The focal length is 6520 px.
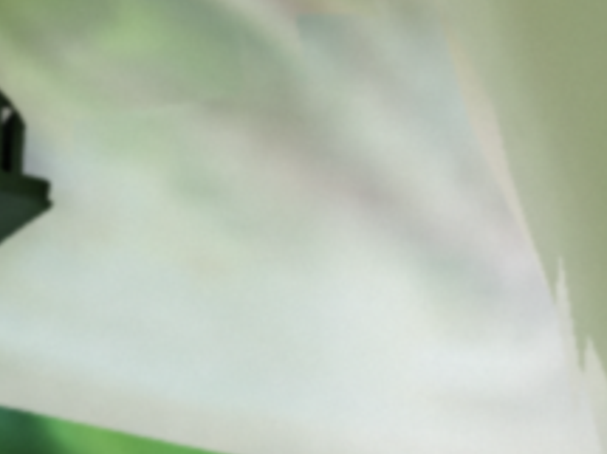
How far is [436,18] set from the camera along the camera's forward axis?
1.604ft

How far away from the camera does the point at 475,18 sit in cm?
49.0

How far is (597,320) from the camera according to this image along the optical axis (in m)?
0.495

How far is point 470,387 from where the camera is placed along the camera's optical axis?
495mm

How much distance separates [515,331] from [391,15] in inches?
1.02

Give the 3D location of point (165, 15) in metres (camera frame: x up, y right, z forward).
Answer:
(0.016, -0.011, 0.498)

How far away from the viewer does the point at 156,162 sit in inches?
19.59

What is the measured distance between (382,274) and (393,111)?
0.041ft

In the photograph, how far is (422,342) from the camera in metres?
0.495

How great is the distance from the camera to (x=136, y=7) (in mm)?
498

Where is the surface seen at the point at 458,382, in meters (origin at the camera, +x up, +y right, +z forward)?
(-0.012, 0.012, 0.495)

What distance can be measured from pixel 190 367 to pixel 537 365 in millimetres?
28

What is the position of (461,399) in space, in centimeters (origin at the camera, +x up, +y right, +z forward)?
(-1.3, 1.2, 49.6)

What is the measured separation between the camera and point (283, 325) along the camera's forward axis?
0.498 metres

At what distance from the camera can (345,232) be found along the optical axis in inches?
19.53
